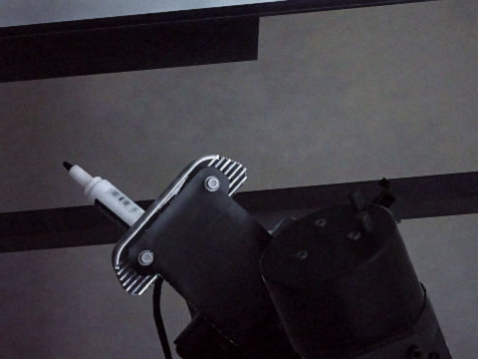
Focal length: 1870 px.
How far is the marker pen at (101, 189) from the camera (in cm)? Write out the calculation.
True size ≈ 1.5 cm
Opposite edges: (90, 203), (108, 181)
Size in the image = sqrt((108 - 90)^2 + (203 - 181)^2) = 28 px
Distance = focal length * true size / size in the image = 1870 * 1.5 / 28 = 100.2 cm
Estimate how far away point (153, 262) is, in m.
0.85
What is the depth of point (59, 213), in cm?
151.2
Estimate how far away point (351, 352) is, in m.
0.78
